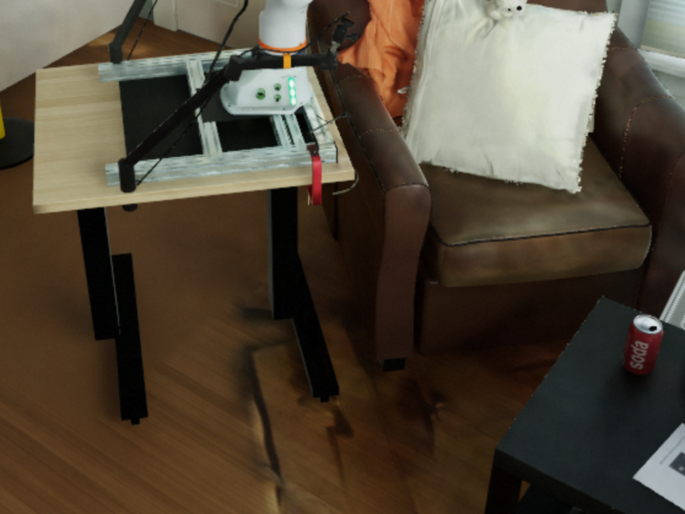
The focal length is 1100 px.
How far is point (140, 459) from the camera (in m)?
2.794
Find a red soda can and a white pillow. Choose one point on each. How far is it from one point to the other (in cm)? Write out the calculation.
Red soda can: pixel (643, 336), depth ~ 226.1 cm
White pillow: pixel (532, 112), depth ~ 275.9 cm
Offset in the image plane ~ 48.1 cm
Depth offset = 275.9 - 226.1 = 49.8 cm
Distance = sqrt(offset in the image plane**2 + depth offset**2) = sqrt(48.1**2 + 49.8**2) = 69.2 cm
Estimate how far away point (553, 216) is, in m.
2.768
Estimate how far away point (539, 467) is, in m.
2.140
